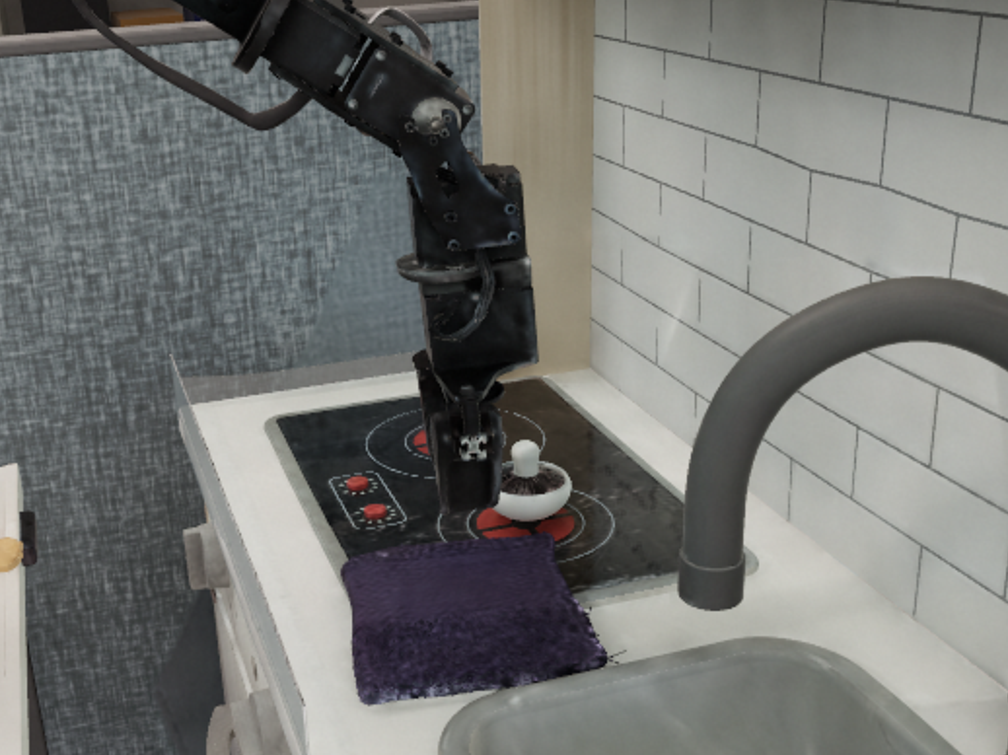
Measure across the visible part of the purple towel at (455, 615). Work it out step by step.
Actual size ≈ 10.2 cm
Edges: (352, 629), (577, 600)
Apparent size = √((577 - 352)² + (629 - 600)²) = 227 px
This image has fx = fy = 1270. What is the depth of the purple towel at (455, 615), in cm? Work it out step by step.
Distance = focal length · actual size / apparent size = 1270 · 10.2 / 227 = 57.1 cm
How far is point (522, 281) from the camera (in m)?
0.535
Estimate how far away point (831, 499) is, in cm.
61.3
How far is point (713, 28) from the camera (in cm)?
65.4
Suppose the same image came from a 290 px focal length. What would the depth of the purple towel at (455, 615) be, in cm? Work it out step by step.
Distance = focal length · actual size / apparent size = 290 · 10.2 / 227 = 13.0 cm
